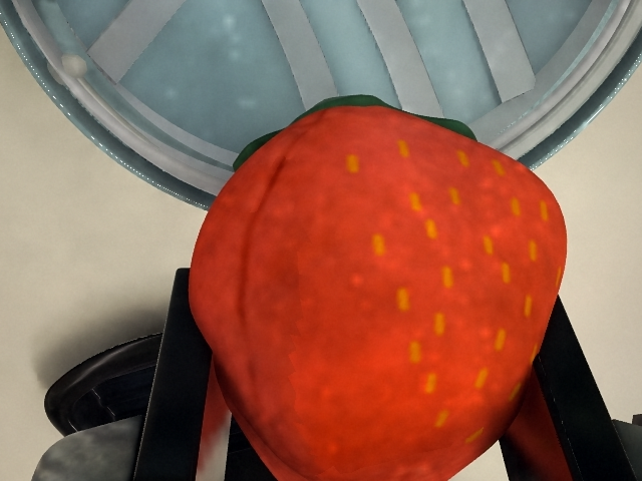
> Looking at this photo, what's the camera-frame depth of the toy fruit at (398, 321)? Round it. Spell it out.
nine centimetres
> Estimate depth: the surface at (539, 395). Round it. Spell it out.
nine centimetres
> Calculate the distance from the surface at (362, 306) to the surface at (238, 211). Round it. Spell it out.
two centimetres
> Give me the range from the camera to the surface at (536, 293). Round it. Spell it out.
nine centimetres
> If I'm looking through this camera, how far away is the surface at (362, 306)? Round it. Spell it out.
nine centimetres
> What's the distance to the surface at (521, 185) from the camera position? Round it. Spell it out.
ten centimetres
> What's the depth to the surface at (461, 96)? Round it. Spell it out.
sixteen centimetres
